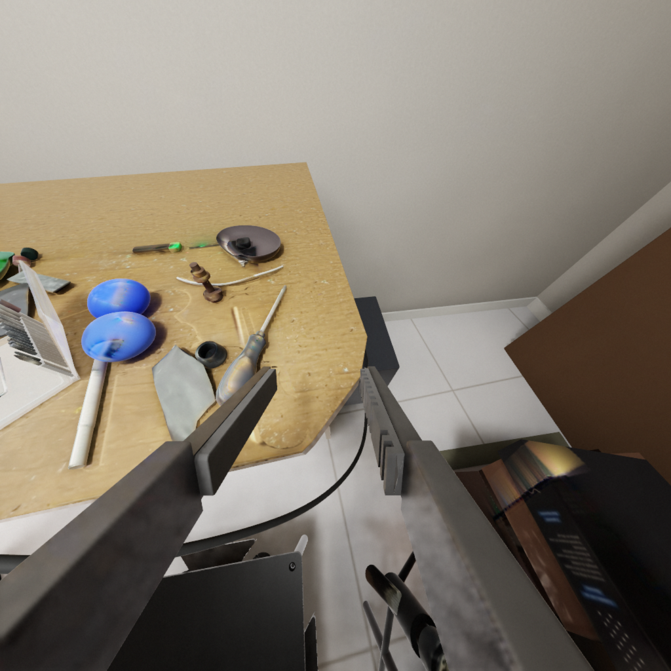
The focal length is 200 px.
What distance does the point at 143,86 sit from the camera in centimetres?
39.2

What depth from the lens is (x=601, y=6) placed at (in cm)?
38.6

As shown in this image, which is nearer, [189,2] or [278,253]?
[278,253]

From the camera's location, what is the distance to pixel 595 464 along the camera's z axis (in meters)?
0.352

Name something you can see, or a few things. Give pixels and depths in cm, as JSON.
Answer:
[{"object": "white rod", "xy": [88, 430], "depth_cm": 14.7}, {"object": "blue egg", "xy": [118, 328], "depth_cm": 16.5}, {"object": "grey sandpaper scrap", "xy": [189, 395], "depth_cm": 16.2}, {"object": "screwdriver", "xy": [229, 387], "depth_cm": 14.8}, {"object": "bit case", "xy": [25, 348], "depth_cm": 15.4}, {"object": "black dish", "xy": [262, 236], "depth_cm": 29.3}]

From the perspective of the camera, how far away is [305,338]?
199 mm

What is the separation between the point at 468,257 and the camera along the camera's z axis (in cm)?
85.2

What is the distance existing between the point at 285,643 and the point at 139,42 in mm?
1078

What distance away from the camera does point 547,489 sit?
33.9cm

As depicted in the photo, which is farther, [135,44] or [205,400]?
[135,44]

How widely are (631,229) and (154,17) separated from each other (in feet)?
5.045

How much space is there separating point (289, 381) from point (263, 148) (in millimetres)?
599

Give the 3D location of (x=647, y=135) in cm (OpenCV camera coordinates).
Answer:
(88.5, -56.9, 57.1)

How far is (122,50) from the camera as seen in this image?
357mm

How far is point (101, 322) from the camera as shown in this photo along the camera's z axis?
0.540 feet

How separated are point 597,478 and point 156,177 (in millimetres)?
999

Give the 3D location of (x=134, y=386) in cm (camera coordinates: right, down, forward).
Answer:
(-17.2, 4.4, 17.2)

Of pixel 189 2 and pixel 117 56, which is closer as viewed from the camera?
pixel 189 2
